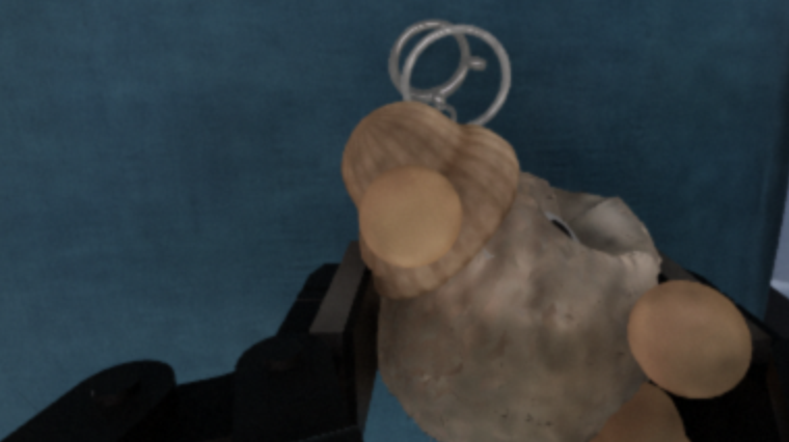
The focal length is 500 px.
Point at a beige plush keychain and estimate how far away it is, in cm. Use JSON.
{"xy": [497, 289], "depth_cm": 8.1}
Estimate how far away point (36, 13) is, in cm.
17.1
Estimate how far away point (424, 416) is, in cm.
8.8
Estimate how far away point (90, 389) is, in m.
0.060
